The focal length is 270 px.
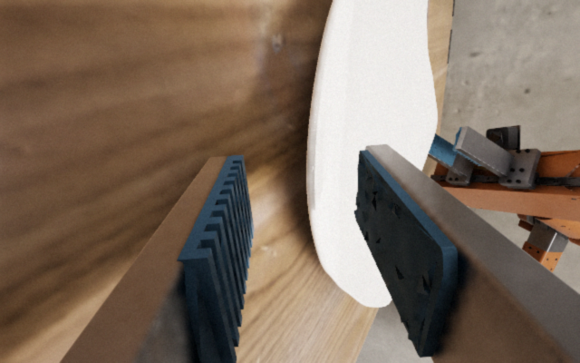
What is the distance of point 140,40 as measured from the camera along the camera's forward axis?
6.3 cm

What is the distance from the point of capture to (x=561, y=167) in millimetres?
254

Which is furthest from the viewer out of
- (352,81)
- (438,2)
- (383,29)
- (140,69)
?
(438,2)

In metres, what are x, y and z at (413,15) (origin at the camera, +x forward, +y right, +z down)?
(0.195, 0.088, -0.117)

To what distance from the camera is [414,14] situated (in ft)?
0.64

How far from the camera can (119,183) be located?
6.4 centimetres

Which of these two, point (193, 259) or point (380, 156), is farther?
point (380, 156)

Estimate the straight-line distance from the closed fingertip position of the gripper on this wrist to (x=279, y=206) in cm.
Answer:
4.3

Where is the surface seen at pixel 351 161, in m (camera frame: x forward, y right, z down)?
(0.151, 0.034, -0.011)

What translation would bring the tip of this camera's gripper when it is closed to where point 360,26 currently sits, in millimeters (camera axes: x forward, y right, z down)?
(50, 29, -74)

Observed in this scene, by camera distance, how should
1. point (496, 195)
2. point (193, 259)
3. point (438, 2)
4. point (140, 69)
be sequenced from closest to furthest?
point (193, 259) → point (140, 69) → point (496, 195) → point (438, 2)

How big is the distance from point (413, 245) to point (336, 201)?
0.288 ft

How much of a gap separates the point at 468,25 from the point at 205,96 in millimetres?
543

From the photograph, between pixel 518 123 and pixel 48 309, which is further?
pixel 518 123

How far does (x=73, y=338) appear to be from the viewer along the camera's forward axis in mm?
60

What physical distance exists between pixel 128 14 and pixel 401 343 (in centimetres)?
101.2

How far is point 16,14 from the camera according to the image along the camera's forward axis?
4.6 centimetres

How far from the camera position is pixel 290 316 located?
0.14 m

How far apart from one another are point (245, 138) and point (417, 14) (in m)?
0.18

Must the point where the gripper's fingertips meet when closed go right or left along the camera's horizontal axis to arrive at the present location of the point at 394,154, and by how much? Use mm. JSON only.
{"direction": "right", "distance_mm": 22}

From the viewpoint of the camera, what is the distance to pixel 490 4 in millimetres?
428

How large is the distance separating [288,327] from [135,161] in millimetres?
116

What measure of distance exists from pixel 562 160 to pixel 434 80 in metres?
0.20

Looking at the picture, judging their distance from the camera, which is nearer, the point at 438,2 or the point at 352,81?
the point at 352,81

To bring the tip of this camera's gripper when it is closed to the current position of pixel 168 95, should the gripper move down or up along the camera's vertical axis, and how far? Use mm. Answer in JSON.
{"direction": "up", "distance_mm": 25}

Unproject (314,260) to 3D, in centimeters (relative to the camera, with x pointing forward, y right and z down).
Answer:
(15.5, 1.4, 4.5)

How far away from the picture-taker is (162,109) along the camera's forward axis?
7.0 cm
